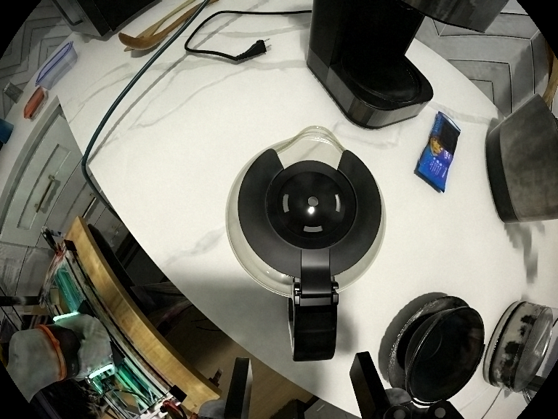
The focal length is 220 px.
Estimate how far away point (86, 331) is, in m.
0.284
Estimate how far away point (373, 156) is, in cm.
24.6
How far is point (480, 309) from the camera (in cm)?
19.5
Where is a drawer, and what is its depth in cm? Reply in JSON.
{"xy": [43, 186], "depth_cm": 43.5}
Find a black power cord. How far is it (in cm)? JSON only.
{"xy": [256, 46], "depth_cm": 27.0}
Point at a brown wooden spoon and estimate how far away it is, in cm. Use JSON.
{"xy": [144, 43], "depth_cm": 27.5}
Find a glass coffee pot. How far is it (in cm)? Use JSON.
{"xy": [320, 238], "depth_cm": 13.0}
